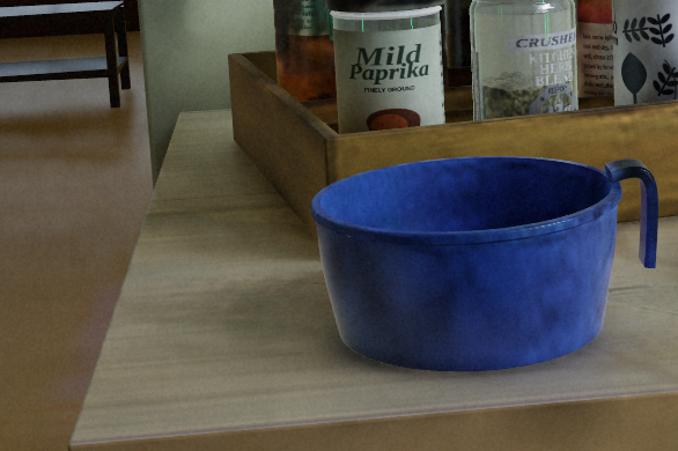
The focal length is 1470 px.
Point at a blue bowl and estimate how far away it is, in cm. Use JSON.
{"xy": [502, 220], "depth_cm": 56.2}
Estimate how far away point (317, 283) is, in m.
0.577
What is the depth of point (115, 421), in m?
0.447
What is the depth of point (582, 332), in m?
0.490
